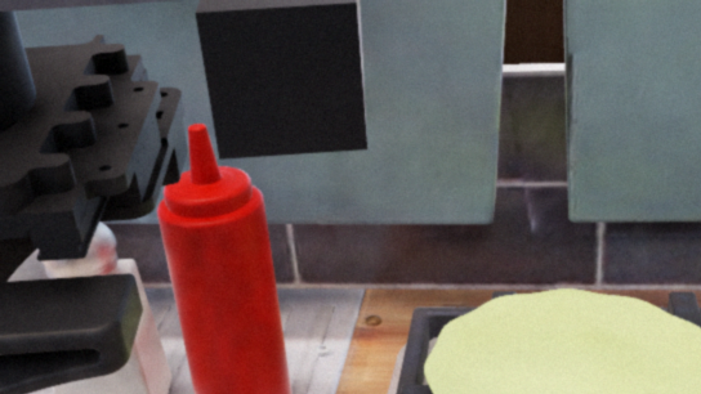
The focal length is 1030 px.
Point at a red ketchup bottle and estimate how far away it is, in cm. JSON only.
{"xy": [236, 308], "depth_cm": 34.2}
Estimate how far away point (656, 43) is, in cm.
34.2
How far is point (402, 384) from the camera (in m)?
0.353
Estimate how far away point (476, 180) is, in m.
0.386
